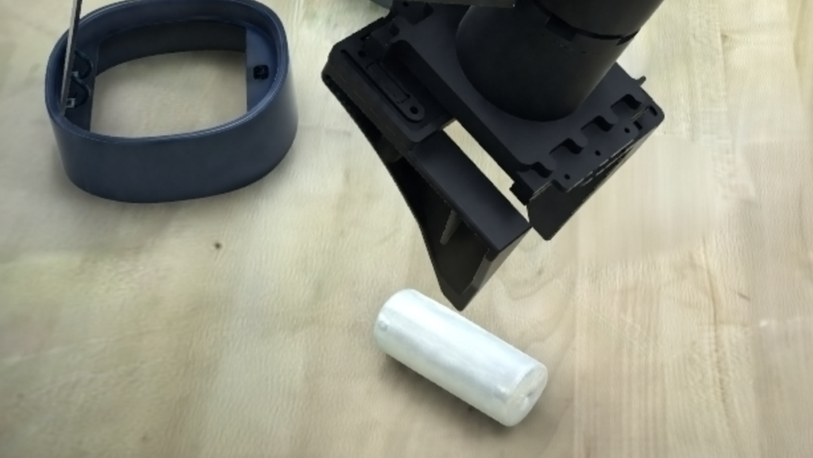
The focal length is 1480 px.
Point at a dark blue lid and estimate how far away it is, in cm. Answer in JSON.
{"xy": [272, 112], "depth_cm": 79.1}
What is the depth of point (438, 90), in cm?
56.1
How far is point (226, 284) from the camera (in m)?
0.747
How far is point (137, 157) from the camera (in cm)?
76.9
